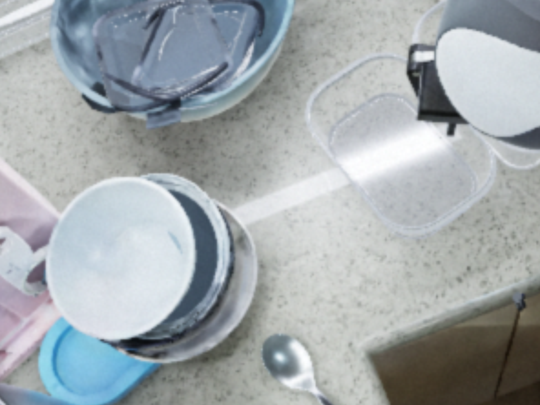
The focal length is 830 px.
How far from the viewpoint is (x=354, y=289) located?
0.81 metres

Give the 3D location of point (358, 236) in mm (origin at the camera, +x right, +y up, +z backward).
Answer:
(90, -34, -833)

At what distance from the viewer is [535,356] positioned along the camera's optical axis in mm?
1239

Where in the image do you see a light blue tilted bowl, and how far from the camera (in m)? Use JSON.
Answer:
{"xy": [112, 259], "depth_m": 0.819}

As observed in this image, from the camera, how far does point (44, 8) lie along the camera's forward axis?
1.02 metres

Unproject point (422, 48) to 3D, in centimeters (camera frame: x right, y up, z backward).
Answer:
(12.4, 12.5, -67.0)

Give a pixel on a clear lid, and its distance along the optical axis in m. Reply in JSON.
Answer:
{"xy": [112, 50], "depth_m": 0.867}

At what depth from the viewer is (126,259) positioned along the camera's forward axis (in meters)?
0.81

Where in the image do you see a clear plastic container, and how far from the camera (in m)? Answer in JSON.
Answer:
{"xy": [385, 132], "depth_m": 0.872}

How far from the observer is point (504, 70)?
0.41 meters

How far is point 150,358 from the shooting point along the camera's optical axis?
787 millimetres

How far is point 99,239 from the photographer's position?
81.6 centimetres

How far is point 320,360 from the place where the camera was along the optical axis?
790 mm
